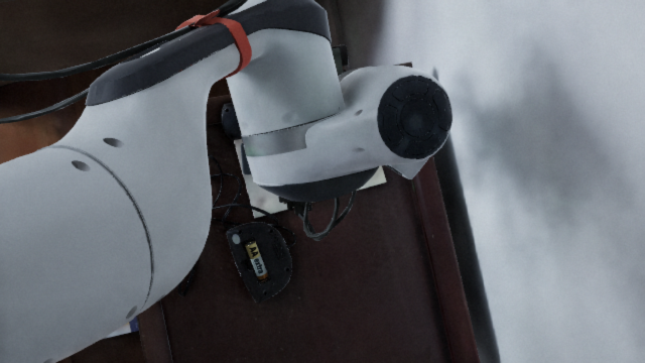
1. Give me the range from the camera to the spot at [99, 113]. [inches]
Approx. 16 inches.
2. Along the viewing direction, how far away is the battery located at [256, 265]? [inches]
Approx. 34 inches.
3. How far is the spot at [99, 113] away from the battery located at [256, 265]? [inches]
Approx. 19 inches.
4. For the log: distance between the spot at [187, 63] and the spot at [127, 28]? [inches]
Approx. 37 inches.
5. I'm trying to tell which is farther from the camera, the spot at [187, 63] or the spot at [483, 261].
The spot at [483, 261].
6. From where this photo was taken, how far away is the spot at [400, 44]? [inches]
Approx. 43 inches.
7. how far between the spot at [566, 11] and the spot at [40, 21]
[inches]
Approx. 36 inches.
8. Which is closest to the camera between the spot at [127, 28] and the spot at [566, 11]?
The spot at [566, 11].
